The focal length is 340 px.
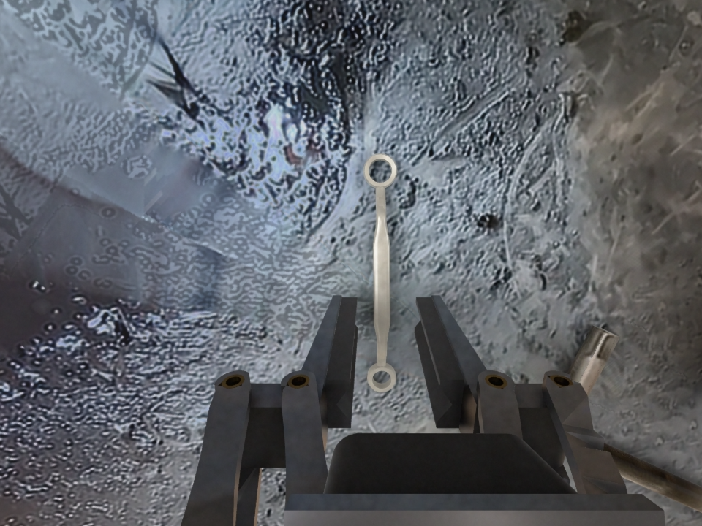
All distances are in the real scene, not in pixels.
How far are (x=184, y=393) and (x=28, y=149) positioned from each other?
0.151 m

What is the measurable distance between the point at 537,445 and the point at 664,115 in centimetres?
17.9

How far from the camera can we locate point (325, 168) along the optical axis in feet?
0.580

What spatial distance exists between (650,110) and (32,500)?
16.20 inches

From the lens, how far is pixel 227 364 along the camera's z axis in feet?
0.645

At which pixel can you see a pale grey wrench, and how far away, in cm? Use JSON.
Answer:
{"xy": [379, 270], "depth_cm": 16.6}

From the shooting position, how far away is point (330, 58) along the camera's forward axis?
168 mm

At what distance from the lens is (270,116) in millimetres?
174

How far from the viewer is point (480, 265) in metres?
0.180

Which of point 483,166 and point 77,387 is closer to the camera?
point 483,166

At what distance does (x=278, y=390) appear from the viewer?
0.100m

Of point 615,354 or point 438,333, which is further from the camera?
point 615,354

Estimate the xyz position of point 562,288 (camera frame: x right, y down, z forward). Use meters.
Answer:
(0.117, 0.014, 0.179)

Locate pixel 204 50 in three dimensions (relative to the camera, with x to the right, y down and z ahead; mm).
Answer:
(-71, -105, 172)

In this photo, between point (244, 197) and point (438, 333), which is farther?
point (244, 197)

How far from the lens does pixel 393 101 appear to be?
6.68 inches

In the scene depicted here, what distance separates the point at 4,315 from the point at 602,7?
0.350m

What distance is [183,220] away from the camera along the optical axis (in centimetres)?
18.5
